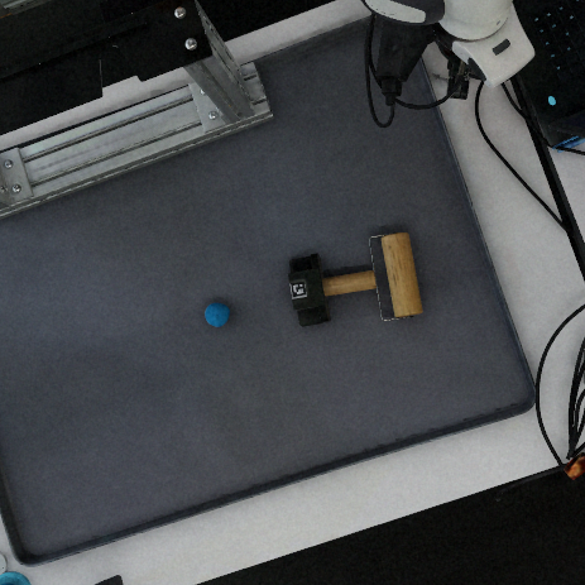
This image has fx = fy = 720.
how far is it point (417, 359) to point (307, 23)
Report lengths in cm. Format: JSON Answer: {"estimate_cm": 53.6}
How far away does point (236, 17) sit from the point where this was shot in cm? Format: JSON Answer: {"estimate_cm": 186.1}
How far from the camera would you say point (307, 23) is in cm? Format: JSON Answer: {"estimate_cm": 111.5}
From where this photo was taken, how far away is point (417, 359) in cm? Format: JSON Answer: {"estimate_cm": 105.2}
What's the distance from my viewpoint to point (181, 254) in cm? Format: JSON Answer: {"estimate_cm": 111.9}
